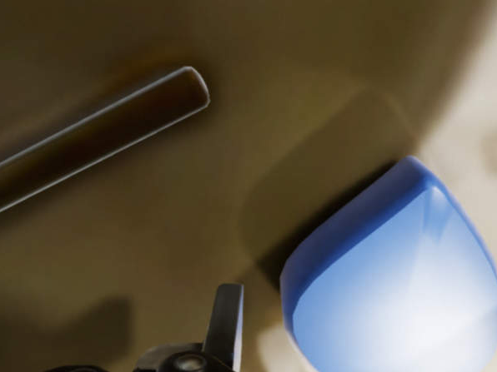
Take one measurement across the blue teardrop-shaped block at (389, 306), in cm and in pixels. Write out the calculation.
Actual size ≈ 6.1 cm
Endpoints: (312, 370), (480, 233)
Size in the image = √((480 − 312)² + (370 − 233)²) = 217 px
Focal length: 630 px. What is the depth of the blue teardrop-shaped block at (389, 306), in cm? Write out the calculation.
Distance = focal length × actual size / size in the image = 630 × 6.1 / 217 = 17.7 cm
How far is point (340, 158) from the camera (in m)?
0.20
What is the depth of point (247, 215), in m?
0.20
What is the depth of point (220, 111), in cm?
19.0
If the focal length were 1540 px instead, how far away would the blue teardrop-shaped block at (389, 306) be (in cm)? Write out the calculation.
Distance = focal length × actual size / size in the image = 1540 × 6.1 / 217 = 43.3 cm
